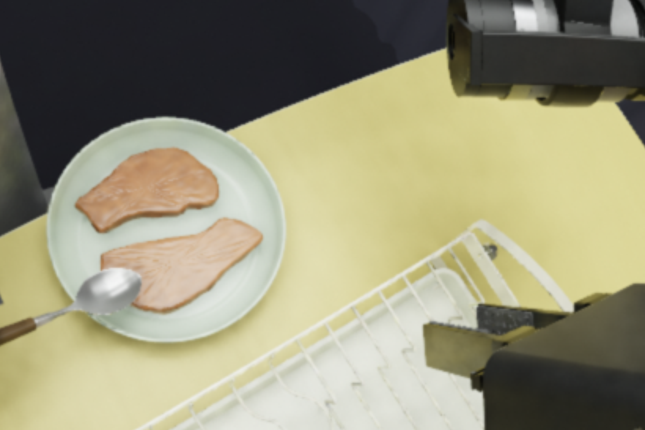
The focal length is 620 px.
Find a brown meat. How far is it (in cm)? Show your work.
Location: (131, 185)
Endpoints: (73, 205), (212, 171)
Size in pixels = √((212 - 73)² + (205 - 171)²) = 143 px
True size ≈ 12.7 cm
Depth = focal length × true size / size in pixels = 620 × 12.7 / 143 = 55.1 cm
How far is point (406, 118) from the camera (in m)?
0.644
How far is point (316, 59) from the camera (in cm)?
155.1
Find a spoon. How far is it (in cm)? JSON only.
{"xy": [125, 284], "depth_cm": 46.5}
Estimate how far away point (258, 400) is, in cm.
50.6
